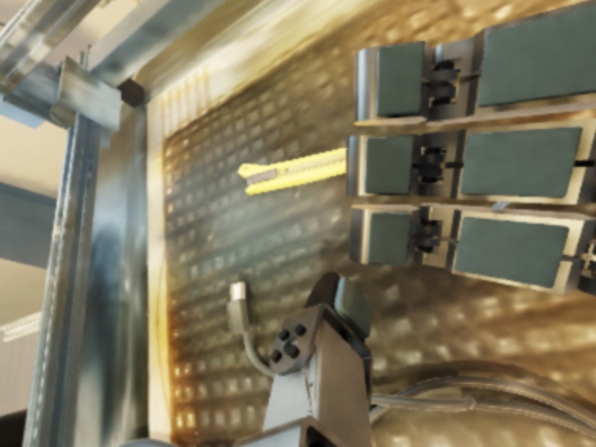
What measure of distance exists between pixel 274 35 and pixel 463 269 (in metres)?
0.27

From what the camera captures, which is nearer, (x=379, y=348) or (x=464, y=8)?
(x=379, y=348)

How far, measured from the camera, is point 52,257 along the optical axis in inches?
8.49

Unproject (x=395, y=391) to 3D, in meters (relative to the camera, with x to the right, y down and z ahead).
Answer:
(0.054, 0.092, 0.130)

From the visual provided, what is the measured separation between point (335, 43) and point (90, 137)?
0.849ft

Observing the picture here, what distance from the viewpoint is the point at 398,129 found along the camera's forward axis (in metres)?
0.17

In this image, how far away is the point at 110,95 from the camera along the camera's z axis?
0.967 ft

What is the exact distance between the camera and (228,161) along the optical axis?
23.4cm

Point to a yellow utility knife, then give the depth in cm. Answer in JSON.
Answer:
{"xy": [253, 173], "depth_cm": 20.9}

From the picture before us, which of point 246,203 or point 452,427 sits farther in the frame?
point 246,203

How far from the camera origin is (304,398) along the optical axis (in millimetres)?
66

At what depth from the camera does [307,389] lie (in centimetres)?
6.7

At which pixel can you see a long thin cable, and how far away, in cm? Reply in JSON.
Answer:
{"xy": [401, 400], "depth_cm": 11.4}

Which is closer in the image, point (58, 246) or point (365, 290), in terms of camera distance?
point (365, 290)

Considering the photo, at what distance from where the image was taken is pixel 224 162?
237 mm

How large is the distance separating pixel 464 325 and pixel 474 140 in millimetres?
93

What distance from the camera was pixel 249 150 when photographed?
226mm

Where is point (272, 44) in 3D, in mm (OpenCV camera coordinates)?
(-23, -171, 247)

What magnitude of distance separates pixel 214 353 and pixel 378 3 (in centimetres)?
30.3
